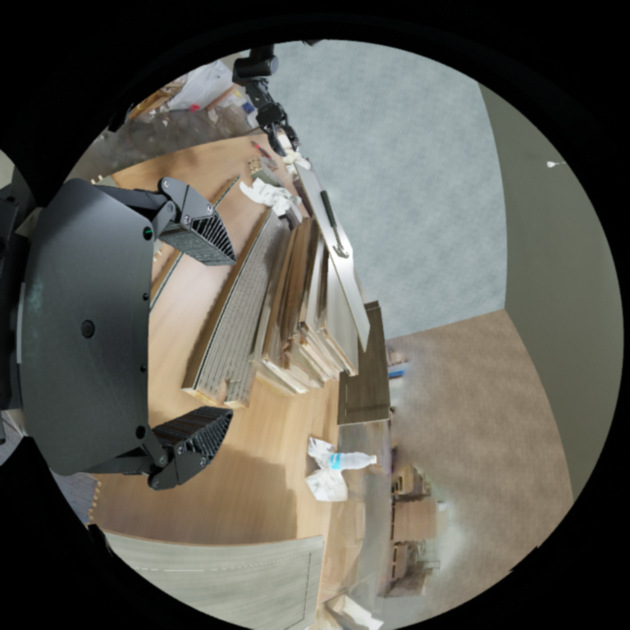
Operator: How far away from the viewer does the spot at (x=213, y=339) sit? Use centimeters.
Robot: 49.6 centimeters from the camera.
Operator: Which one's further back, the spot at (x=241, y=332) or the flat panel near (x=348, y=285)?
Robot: The flat panel near (x=348, y=285) is further.
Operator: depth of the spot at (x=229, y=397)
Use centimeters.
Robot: Looks like 52.1 centimeters.
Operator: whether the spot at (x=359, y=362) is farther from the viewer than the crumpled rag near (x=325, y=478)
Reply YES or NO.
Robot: YES
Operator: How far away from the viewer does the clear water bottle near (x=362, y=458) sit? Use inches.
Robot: It's roughly 30.2 inches from the lens.
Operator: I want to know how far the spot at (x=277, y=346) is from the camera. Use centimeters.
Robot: Close to 64.1 centimeters.
